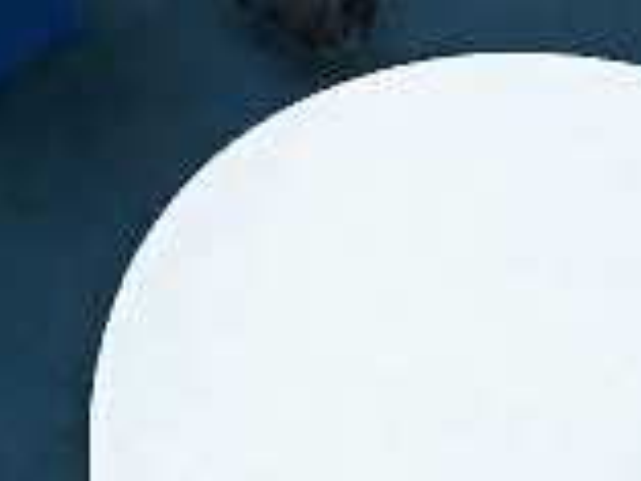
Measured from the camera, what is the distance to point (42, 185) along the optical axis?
0.899 ft

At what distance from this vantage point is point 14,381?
24.2 centimetres

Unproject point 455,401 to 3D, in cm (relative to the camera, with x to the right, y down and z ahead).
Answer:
(2.7, 3.5, 25.5)

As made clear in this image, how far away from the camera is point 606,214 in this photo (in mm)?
288

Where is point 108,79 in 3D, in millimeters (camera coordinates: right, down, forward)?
(-58, -44, 298)

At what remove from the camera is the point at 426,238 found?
277 millimetres

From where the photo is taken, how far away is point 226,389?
24.1cm

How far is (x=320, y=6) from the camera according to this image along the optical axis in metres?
0.290

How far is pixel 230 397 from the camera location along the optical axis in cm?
24.1

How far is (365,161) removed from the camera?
279 millimetres

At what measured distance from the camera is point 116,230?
270 millimetres
